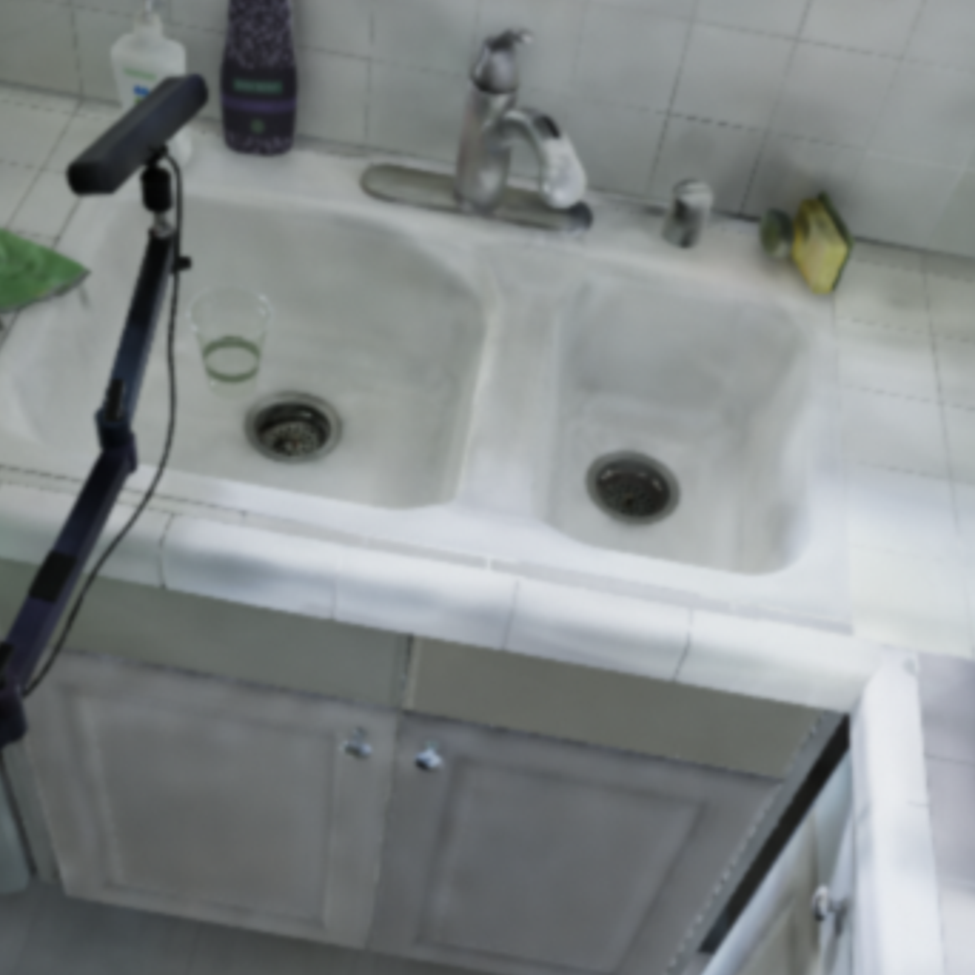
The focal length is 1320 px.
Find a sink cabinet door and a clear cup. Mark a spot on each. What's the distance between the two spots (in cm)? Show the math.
Sink cabinet door: pixel (563, 831), depth ~ 147.4 cm
Clear cup: pixel (243, 317), depth ~ 153.6 cm
Gap in the image plane ~ 68.8 cm
Depth gap = 153.6 - 147.4 = 6.2 cm
Straight-line distance = sqrt(gap in the image plane**2 + depth gap**2) = sqrt(68.8**2 + 6.2**2) = 69.1 cm
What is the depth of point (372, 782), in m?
1.449
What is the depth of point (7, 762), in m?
1.568
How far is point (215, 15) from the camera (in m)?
1.458
